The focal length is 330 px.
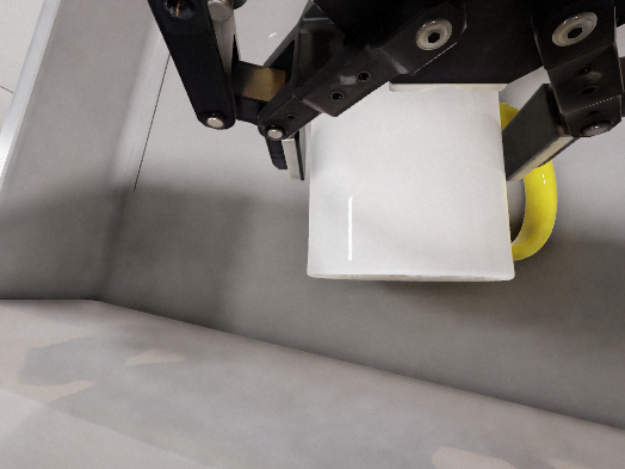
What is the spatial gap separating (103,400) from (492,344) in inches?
6.56

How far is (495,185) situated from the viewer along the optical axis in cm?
11.7

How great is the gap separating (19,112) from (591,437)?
30.6 centimetres

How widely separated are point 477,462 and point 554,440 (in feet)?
0.166

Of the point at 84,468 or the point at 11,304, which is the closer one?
the point at 84,468

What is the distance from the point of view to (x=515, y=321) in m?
0.168

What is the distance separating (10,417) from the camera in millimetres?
77

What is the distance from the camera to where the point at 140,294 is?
0.711ft

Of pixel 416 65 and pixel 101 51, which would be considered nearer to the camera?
pixel 416 65

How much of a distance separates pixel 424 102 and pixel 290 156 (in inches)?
2.00

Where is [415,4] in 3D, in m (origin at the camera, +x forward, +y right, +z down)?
(0.060, 0.019, -0.042)

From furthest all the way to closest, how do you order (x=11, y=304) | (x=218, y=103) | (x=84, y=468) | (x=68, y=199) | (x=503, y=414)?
(x=68, y=199), (x=11, y=304), (x=503, y=414), (x=218, y=103), (x=84, y=468)

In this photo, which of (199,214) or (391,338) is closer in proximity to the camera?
(391,338)

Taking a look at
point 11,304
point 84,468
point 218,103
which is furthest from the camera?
point 11,304

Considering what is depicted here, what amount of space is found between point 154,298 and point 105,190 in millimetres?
83

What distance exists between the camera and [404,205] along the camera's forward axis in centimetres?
10.8

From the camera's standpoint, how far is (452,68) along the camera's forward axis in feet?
0.272

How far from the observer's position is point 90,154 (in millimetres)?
211

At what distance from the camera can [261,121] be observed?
103mm

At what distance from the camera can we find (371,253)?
109mm

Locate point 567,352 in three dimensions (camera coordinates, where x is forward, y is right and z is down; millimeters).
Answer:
(162, 121, 56)

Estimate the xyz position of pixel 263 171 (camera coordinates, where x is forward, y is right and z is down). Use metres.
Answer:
(0.212, -0.032, -0.041)

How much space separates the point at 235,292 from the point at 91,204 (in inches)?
4.52
